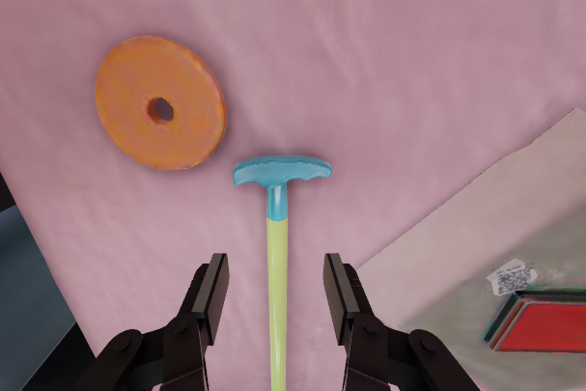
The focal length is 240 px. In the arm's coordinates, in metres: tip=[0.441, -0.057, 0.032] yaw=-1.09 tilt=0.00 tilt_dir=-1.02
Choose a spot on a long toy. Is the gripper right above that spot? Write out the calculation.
Long toy: at (275, 178)
Where the gripper would land: (276, 209)
Error right in the picture ≈ 0.000 m
Error up in the picture ≈ 0.027 m
Picture right, in the arm's axes = (cos(yaw), sin(yaw)) = (cos(-1.09), sin(-1.09)) = (0.462, -0.887)
Picture up, in the arm's axes = (-sin(yaw), cos(yaw)) = (0.887, 0.462)
Move = error right · picture right + error up · picture up = 0.000 · (0.462, -0.887) + 0.027 · (0.887, 0.462) = (0.024, 0.012) m
Goal = tip + move = (0.441, -0.057) + (0.024, 0.012) = (0.465, -0.045) m
Distance to move = √(0.024² + 0.012²) = 0.027 m
Lined up (within 0.02 m)? 0.027 ≥ 0.02, so no
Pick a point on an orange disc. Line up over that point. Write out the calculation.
Orange disc: at (204, 121)
Where the gripper would land: (276, 209)
Error right in the picture ≈ -0.051 m
Error up in the picture ≈ 0.069 m
Picture right, in the arm's axes = (cos(yaw), sin(yaw)) = (cos(-1.09), sin(-1.09)) = (0.462, -0.887)
Picture up, in the arm's axes = (-sin(yaw), cos(yaw)) = (0.887, 0.462)
Move = error right · picture right + error up · picture up = -0.051 · (0.462, -0.887) + 0.069 · (0.887, 0.462) = (0.038, 0.077) m
Goal = tip + move = (0.441, -0.057) + (0.038, 0.077) = (0.479, 0.020) m
Distance to move = √(0.038² + 0.077²) = 0.086 m
Lined up to begin with (within 0.02 m)? 0.086 ≥ 0.02, so no
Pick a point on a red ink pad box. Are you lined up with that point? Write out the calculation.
Red ink pad box: at (500, 316)
Where the gripper would land: (276, 209)
Error right in the picture ≈ 0.233 m
Error up in the picture ≈ -0.131 m
Picture right, in the arm's axes = (cos(yaw), sin(yaw)) = (cos(-1.09), sin(-1.09)) = (0.462, -0.887)
Picture up, in the arm's axes = (-sin(yaw), cos(yaw)) = (0.887, 0.462)
Move = error right · picture right + error up · picture up = 0.233 · (0.462, -0.887) + (-0.131) · (0.887, 0.462) = (-0.009, -0.267) m
Goal = tip + move = (0.441, -0.057) + (-0.009, -0.267) = (0.432, -0.324) m
Distance to move = √((-0.009)² + (-0.267)²) = 0.267 m
Lined up (within 0.02 m)? 0.267 ≥ 0.02, so no
